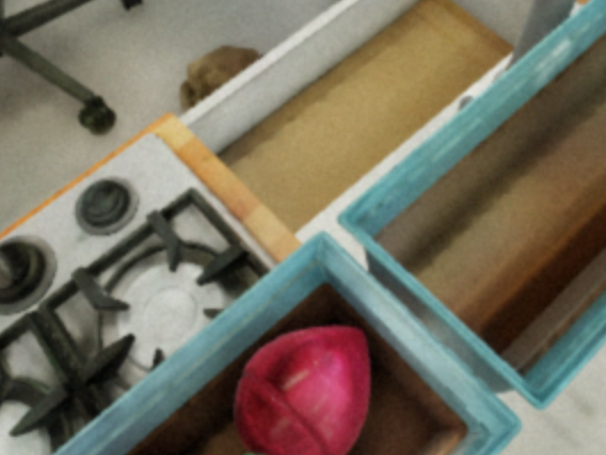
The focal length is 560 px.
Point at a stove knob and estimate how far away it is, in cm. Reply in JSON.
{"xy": [17, 282], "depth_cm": 38.8}
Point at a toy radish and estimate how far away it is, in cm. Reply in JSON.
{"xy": [325, 369], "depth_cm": 20.3}
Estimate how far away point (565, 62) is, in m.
0.278
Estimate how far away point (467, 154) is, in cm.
26.3
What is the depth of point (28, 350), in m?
0.378
